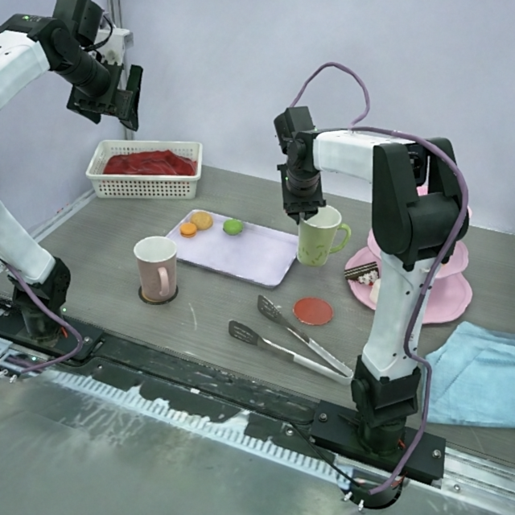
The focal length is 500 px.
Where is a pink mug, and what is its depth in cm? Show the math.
Location: (155, 274)
Endpoints: (155, 236), (155, 300)
Apparent size = 300 − 236 = 64 px
True size ≈ 13.1 cm
Distance = focal length × true size / apparent size = 500 × 13.1 / 64 = 102.3 cm
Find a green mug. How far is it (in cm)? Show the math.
Location: (323, 231)
Endpoints: (298, 234), (349, 238)
Apparent size = √((349 − 298)² + (238 − 234)²) = 51 px
True size ≈ 10.3 cm
Distance = focal length × true size / apparent size = 500 × 10.3 / 51 = 101.0 cm
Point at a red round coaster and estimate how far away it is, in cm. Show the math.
Location: (319, 316)
Endpoints: (292, 311), (332, 311)
Apparent size = 332 − 292 = 40 px
True size ≈ 8.3 cm
Distance = focal length × true size / apparent size = 500 × 8.3 / 40 = 103.8 cm
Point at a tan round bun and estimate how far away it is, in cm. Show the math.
Location: (196, 218)
Endpoints: (194, 212), (208, 228)
Apparent size = √((208 − 194)² + (228 − 212)²) = 21 px
True size ≈ 5.5 cm
Distance = focal length × true size / apparent size = 500 × 5.5 / 21 = 131.0 cm
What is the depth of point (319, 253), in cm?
102.9
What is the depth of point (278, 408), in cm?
84.2
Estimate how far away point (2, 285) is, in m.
1.054
